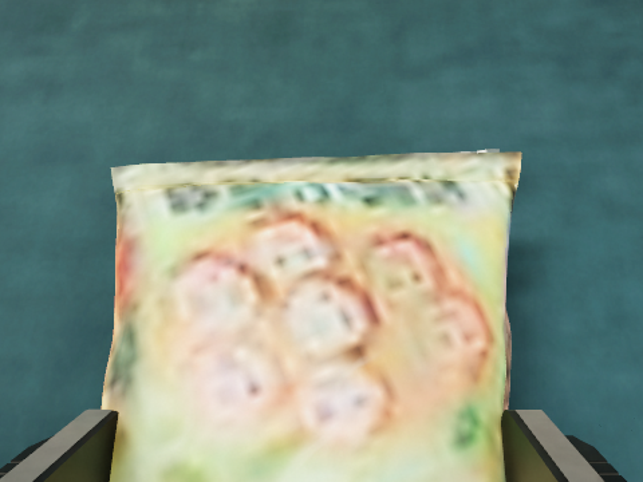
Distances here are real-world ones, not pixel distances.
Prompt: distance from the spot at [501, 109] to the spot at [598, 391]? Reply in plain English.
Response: The spot at [501, 109] and the spot at [598, 391] are 0.096m apart.

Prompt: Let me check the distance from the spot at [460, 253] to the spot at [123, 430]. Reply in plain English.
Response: The spot at [123, 430] lies at a distance from the spot at [460, 253] of about 0.074m.

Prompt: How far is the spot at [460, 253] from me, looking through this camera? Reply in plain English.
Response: The spot at [460, 253] appears at a camera distance of 0.121m.

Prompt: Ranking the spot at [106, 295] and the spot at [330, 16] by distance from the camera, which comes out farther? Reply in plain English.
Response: Comparing the spot at [330, 16] and the spot at [106, 295], the more distant object is the spot at [330, 16].

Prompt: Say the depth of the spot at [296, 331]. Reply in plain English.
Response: Relative to the camera, the spot at [296, 331] sits at a depth of 0.112m.

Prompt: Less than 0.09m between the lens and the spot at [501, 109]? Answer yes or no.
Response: no

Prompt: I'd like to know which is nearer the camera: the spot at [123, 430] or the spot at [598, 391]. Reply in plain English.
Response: Comparing how far the spot at [123, 430] and the spot at [598, 391] are from the camera, the nearer is the spot at [123, 430].

